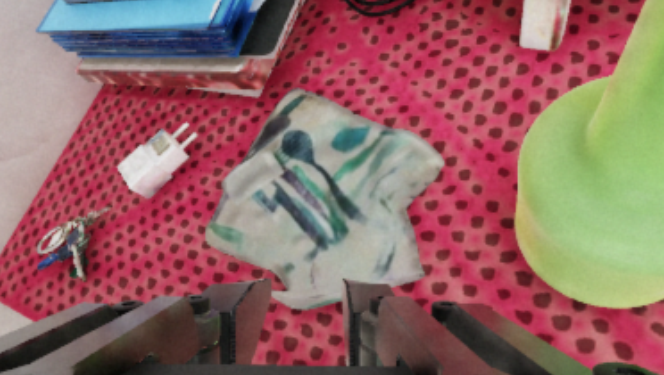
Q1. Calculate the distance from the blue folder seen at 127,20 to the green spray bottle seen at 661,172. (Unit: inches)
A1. 14.4

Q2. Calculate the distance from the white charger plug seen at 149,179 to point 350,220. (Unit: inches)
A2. 7.1

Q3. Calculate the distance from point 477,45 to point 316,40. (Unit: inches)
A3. 5.4

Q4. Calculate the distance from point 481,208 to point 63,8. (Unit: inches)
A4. 16.2

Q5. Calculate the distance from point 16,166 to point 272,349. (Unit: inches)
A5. 14.9

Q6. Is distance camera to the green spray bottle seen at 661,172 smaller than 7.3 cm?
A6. No

